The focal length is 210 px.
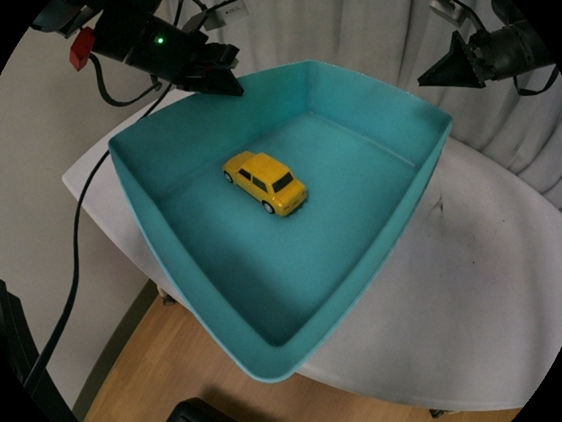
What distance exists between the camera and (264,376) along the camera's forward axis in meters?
0.062

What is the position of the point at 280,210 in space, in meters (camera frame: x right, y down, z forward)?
(0.000, 0.000, 0.216)

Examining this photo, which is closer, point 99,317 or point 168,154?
point 168,154

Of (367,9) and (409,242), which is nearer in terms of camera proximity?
(409,242)

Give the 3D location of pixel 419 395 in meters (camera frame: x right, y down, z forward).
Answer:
(0.124, 0.165, 0.113)

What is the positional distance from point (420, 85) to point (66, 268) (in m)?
0.899

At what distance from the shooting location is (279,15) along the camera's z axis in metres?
0.344

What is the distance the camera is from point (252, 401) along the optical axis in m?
0.600

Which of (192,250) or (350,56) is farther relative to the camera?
(350,56)

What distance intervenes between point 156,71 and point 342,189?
0.246 m

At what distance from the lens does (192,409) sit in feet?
1.378

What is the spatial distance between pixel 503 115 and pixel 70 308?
69.2cm

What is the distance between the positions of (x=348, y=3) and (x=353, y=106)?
9.63 inches

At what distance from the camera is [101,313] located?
0.554 metres

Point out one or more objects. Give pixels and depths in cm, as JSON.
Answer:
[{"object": "turquoise storage box", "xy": [302, 255], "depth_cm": 20.3}, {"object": "yellow toy car", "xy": [273, 179], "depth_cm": 21.2}]

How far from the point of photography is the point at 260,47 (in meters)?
0.421

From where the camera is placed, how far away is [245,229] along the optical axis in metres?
0.222

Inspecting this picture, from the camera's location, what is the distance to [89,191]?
270mm
